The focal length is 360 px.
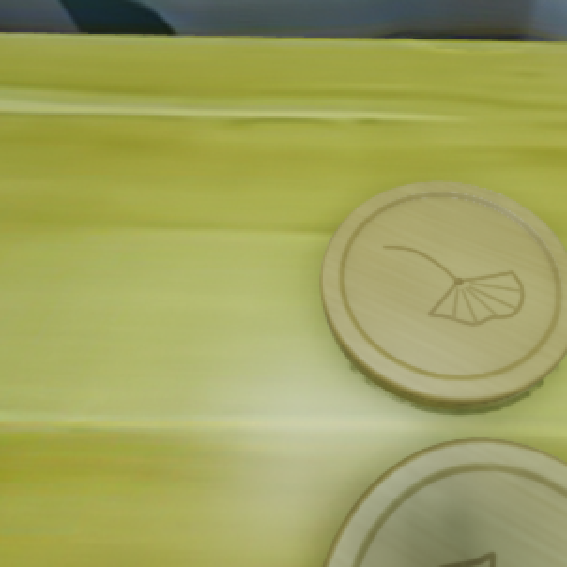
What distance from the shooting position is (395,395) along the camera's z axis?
0.09m

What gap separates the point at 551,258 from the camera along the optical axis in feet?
0.30

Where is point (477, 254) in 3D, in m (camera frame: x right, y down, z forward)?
(0.062, -0.008, 0.099)

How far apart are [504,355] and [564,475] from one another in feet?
0.10

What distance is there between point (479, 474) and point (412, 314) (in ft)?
0.14

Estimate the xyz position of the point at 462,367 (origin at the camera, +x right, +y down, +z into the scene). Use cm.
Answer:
(4.9, 2.3, 8.3)

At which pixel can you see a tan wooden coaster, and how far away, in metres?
(502, 320), 0.086 metres

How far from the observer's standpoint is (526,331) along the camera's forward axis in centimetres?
8.3

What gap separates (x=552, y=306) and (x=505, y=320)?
1.5 centimetres

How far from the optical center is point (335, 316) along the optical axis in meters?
0.10

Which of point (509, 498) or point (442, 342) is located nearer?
point (509, 498)

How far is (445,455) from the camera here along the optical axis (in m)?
0.07

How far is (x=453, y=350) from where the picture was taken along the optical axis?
86 mm

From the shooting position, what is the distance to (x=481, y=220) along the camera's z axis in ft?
0.35

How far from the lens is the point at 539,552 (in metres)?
0.06

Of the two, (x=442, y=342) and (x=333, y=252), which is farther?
(x=333, y=252)

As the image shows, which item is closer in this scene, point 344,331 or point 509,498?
point 509,498
